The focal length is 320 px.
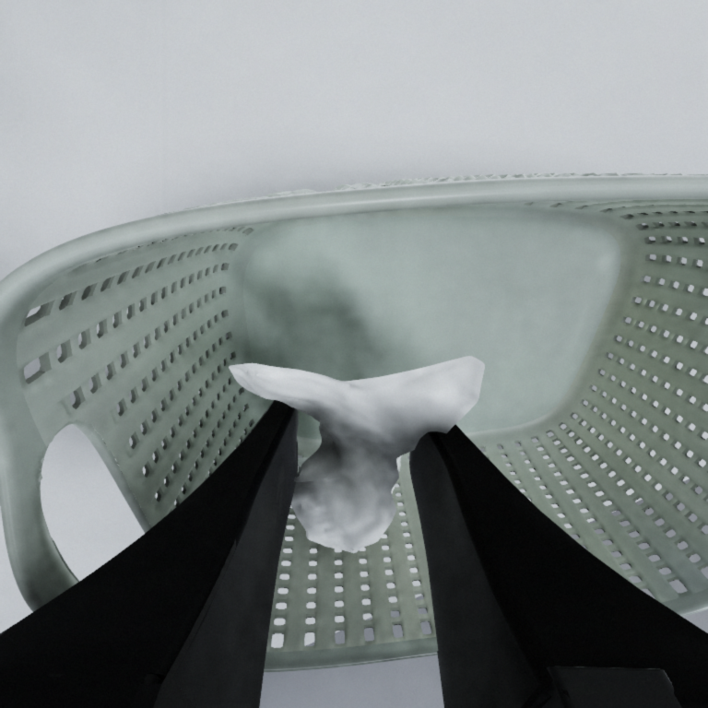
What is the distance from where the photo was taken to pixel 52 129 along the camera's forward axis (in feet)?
0.345

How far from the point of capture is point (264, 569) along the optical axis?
0.217ft

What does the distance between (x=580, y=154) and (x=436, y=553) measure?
0.149 metres

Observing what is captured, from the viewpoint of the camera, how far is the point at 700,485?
5.24 inches

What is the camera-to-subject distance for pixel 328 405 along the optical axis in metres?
0.071

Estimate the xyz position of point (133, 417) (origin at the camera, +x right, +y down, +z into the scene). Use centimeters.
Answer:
(-5.6, 1.6, 8.2)

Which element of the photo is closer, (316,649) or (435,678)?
(316,649)

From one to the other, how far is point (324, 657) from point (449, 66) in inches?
8.12

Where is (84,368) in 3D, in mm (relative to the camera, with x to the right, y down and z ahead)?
(-53, 3, 64)

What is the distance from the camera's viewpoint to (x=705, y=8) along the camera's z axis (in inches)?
4.17

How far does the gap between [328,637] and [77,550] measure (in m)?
0.206

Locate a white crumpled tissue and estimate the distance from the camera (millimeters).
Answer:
(377,429), 78 millimeters

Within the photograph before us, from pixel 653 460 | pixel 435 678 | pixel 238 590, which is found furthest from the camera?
pixel 435 678

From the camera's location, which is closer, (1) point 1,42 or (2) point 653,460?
(1) point 1,42

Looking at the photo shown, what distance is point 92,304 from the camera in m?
0.061

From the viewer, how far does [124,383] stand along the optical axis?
78 mm

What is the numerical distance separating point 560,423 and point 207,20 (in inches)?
9.06

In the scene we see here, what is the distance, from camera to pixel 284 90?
106mm
